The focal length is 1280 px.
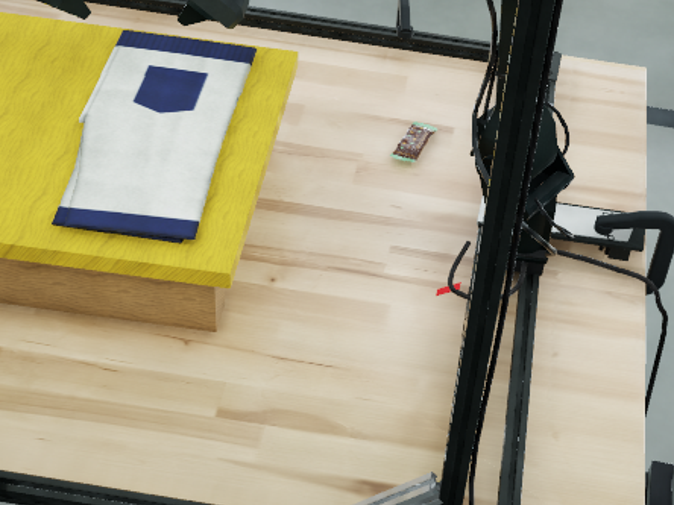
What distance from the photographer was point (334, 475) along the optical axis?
1.166 meters

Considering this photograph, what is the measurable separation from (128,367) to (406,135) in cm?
45.5

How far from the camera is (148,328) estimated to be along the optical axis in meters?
1.288

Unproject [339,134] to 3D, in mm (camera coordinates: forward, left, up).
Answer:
(1523, -3, 140)

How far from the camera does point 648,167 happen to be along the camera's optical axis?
2881mm

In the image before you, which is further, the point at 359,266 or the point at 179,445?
the point at 359,266

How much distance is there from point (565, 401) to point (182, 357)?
14.80 inches

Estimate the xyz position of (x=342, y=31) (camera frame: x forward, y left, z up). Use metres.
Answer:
(1.650, -0.007, 0.285)

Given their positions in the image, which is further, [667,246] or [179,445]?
[667,246]

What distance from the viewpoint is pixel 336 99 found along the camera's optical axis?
157.1 centimetres

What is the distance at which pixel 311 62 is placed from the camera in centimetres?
162.4

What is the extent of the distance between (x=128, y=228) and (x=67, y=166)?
0.121 meters

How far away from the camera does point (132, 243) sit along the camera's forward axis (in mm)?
1221

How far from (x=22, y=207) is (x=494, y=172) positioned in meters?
0.606

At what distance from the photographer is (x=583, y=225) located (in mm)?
1384

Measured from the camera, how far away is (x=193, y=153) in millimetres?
1306

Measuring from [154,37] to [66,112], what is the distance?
0.501 ft

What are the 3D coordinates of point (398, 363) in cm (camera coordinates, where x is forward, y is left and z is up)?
(126.6, -6.1, -11.0)

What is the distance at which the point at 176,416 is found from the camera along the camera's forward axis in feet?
3.967

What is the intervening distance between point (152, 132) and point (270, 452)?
36.2cm
